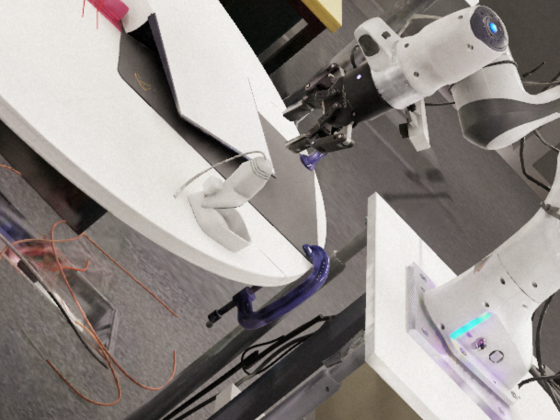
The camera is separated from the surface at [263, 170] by 3.25 meters.
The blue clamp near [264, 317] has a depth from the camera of 3.52 meters.
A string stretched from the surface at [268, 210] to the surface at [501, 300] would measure 0.40 meters.
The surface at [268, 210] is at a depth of 3.54 meters.
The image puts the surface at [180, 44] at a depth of 3.55 meters.
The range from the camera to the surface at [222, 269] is 3.25 meters.
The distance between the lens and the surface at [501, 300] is 3.65 meters.
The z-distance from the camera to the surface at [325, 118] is 3.30 meters.
